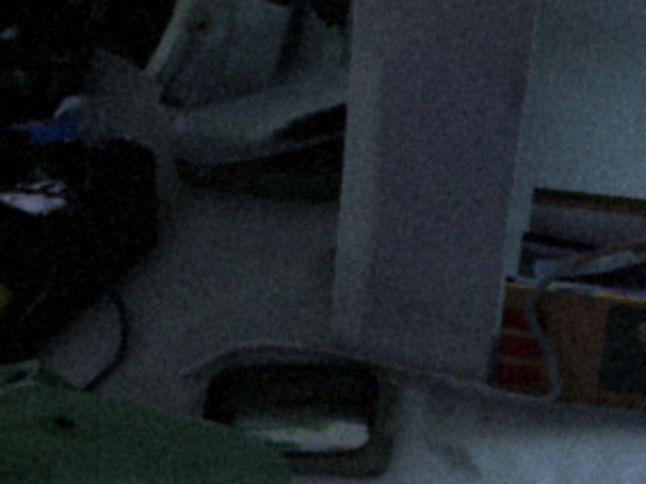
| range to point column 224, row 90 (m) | 1.52 |
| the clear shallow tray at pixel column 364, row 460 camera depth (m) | 1.44 |
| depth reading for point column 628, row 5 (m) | 1.69 |
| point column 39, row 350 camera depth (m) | 1.50 |
